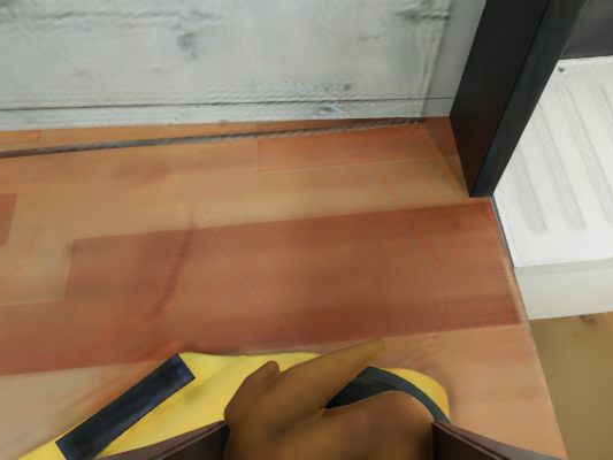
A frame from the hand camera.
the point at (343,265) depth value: 22 centimetres
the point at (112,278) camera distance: 23 centimetres
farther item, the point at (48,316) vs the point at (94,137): The point at (94,137)
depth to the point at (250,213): 24 centimetres
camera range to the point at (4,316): 22 centimetres
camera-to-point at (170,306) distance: 22 centimetres
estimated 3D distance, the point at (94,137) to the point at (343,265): 15 centimetres
